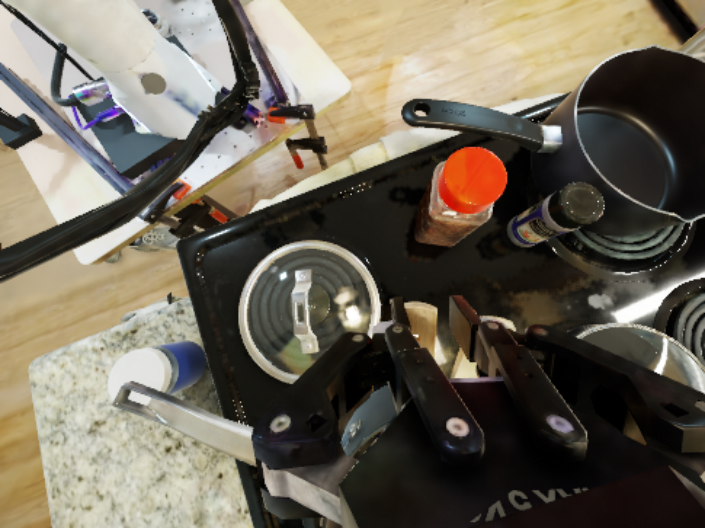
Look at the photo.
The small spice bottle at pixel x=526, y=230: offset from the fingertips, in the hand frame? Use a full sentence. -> The small spice bottle at pixel x=526, y=230 is 15.9cm to the right, 2.6cm up and 17.0cm forward.
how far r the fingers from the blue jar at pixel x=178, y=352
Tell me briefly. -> Estimated at 34.8cm.
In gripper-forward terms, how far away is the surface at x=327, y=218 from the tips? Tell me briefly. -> 22.4cm more.
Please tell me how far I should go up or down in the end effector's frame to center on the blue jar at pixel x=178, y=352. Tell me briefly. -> Shift 13.0cm down.
